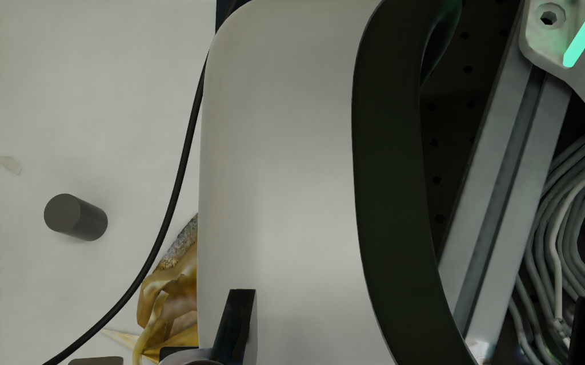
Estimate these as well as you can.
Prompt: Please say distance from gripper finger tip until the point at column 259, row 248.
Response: 55 millimetres

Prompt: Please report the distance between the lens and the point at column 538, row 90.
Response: 337 millimetres

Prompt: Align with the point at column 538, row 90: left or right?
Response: right

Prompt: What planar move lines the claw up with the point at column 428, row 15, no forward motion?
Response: 19 millimetres to the right; 83 millimetres up

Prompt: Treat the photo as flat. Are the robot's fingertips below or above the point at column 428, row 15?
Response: below

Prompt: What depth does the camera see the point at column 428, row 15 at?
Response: 222 millimetres

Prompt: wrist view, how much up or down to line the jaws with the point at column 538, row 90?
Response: 42 millimetres up

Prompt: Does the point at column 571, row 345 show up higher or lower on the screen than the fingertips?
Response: lower

